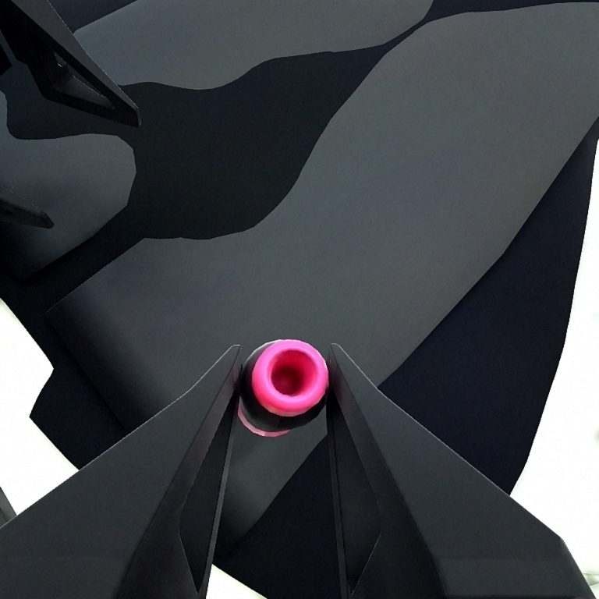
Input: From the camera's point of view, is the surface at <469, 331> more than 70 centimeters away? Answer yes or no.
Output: no
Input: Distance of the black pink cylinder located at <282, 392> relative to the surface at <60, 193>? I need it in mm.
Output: 333 millimeters
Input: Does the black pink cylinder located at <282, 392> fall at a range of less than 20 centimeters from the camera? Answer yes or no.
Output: yes
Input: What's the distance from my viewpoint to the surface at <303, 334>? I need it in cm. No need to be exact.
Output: 28 centimeters
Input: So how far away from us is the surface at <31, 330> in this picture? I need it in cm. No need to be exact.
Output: 30 centimeters
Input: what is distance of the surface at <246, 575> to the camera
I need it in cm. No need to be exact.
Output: 24 centimeters
